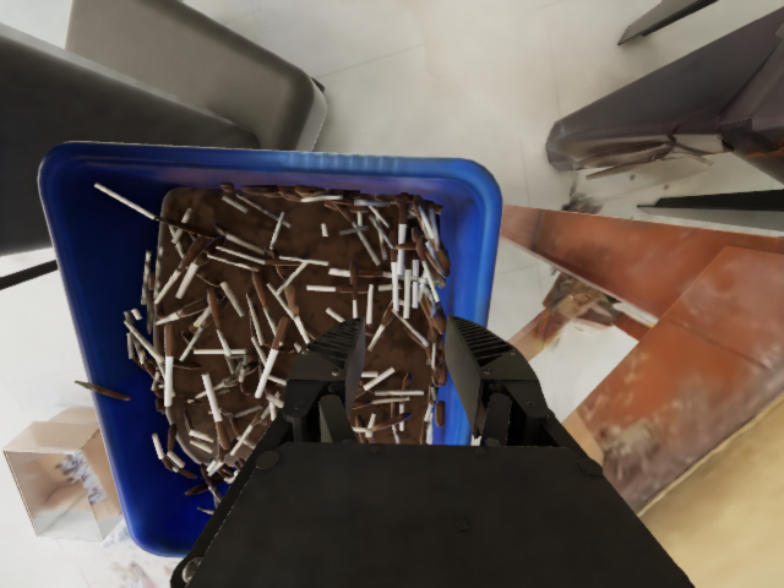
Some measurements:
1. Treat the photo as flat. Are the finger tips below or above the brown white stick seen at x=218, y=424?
above
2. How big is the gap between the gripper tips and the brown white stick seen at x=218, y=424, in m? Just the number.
0.176
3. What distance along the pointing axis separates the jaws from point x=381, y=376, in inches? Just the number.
2.4
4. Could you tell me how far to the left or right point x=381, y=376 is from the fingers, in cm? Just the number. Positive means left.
1.6
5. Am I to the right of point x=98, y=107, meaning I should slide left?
yes
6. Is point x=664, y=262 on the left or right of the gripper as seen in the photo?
right
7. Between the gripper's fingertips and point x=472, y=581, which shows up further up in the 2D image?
the gripper's fingertips
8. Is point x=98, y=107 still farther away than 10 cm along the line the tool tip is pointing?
yes
